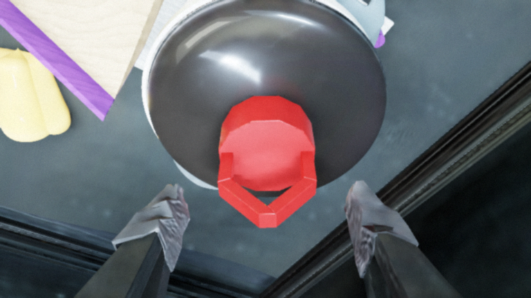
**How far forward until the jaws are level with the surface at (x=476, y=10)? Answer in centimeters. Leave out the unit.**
11.2

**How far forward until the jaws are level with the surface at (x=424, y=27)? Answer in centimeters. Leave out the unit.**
11.2

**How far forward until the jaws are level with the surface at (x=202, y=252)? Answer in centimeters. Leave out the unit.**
11.6

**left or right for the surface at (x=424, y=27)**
right

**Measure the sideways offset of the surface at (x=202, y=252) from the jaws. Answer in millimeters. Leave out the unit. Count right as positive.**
-63

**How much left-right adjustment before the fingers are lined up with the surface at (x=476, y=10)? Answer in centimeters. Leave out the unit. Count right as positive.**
11.8

